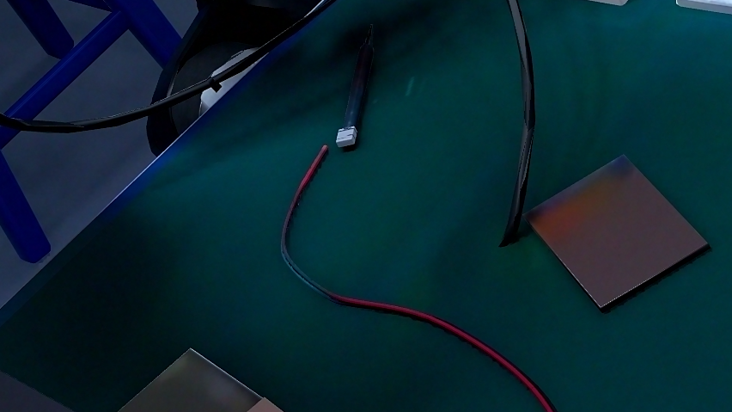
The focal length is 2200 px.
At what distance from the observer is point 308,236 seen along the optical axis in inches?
45.82

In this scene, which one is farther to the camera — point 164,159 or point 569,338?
point 164,159

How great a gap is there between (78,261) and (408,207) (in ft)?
0.66

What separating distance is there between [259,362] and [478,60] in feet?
0.75

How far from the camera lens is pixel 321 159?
1.21m

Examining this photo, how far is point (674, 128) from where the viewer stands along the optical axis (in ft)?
3.65

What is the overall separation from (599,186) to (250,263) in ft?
0.64

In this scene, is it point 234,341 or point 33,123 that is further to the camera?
point 33,123

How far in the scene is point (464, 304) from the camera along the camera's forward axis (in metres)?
1.08

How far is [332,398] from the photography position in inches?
41.85

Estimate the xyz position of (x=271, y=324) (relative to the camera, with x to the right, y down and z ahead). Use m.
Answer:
(-0.048, 0.061, 1.122)

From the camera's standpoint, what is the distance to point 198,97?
1423 mm

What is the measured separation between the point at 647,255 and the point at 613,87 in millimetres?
141

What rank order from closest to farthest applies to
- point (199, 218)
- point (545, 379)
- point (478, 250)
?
1. point (545, 379)
2. point (478, 250)
3. point (199, 218)

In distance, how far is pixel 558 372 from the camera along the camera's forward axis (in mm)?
1016

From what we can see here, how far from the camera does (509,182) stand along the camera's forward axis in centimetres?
113.1

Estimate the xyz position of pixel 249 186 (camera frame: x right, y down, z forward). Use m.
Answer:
(-0.065, -0.011, 1.217)

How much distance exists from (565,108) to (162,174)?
0.24 m

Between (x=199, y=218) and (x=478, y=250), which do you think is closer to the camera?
(x=478, y=250)

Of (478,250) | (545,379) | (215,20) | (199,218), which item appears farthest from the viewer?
(215,20)

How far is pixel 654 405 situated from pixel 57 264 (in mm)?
400

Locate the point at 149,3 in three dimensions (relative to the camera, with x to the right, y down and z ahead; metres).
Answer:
(-0.260, -0.242, 2.638)

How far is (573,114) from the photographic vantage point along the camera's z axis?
45.36 inches
